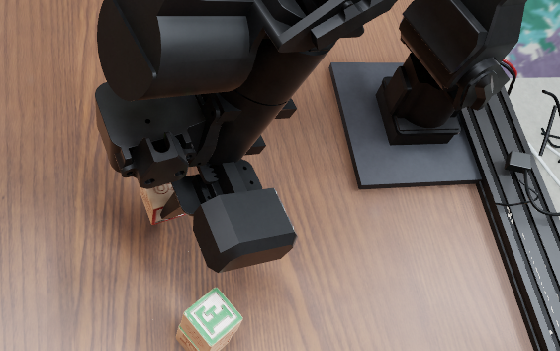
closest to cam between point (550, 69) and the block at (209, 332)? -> block at (209, 332)
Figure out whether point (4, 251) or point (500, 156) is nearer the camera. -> point (4, 251)
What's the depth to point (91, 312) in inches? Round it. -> 19
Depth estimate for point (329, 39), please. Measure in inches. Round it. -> 12
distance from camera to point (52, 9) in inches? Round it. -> 24
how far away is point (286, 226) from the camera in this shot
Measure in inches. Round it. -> 16
